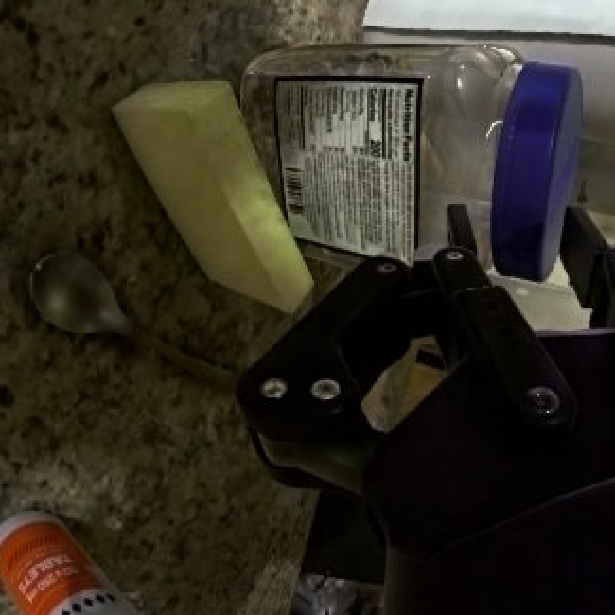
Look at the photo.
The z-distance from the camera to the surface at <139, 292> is 227 mm.
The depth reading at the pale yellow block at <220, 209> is 182 mm.
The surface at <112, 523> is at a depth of 244 mm.
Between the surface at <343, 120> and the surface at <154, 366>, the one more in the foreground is the surface at <343, 120>.
